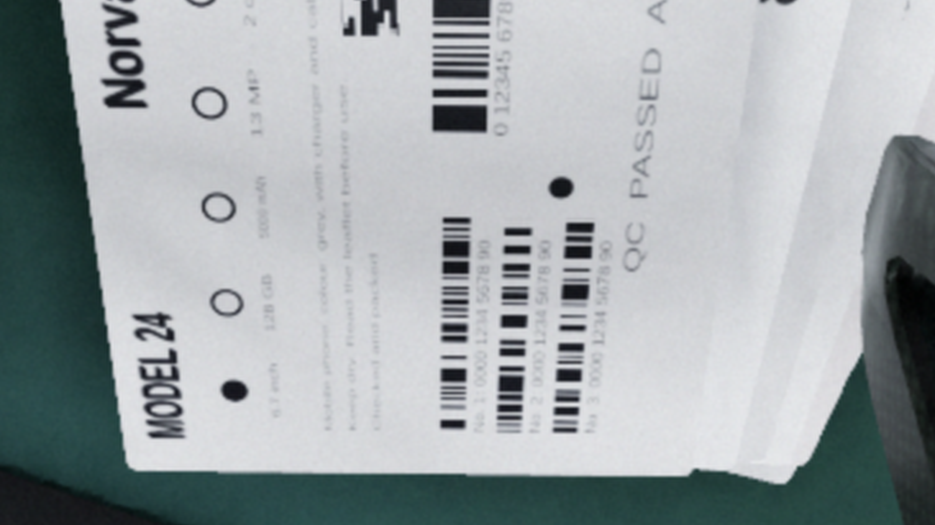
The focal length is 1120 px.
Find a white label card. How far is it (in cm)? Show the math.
Pixel: (508, 231)
Endpoints: (84, 166), (732, 172)
Apparent size = √((732 − 84)² + (172 − 166)²) = 648 px
Physical size ≈ 7.2 cm
Distance = focal length × physical size / apparent size = 1120 × 7.2 / 648 = 12.4 cm
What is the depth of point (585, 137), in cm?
12.3
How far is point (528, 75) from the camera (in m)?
0.119
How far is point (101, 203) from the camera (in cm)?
12.6
